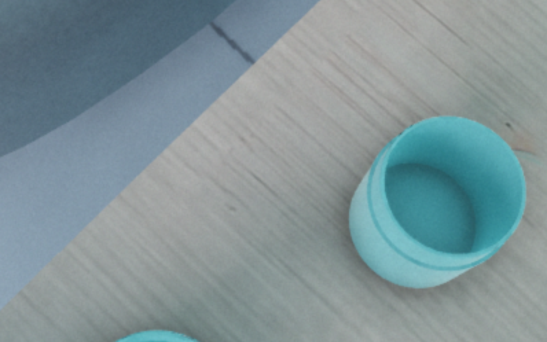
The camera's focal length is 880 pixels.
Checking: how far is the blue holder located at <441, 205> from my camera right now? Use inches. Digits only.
13.5
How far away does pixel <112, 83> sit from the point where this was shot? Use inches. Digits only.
22.1
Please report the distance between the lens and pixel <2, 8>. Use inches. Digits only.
16.4
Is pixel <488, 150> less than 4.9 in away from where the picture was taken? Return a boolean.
False
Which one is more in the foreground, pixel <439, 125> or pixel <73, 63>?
pixel <439, 125>
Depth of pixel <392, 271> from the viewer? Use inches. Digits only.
12.5
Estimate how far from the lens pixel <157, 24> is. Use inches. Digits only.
20.8
